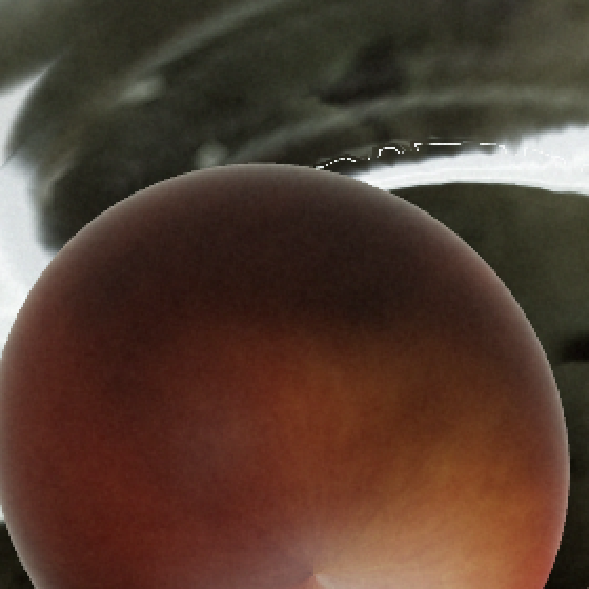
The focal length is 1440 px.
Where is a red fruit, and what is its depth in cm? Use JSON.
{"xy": [242, 373], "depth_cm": 14.3}
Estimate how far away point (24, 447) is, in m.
0.16
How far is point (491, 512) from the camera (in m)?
0.15
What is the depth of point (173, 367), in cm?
14.6
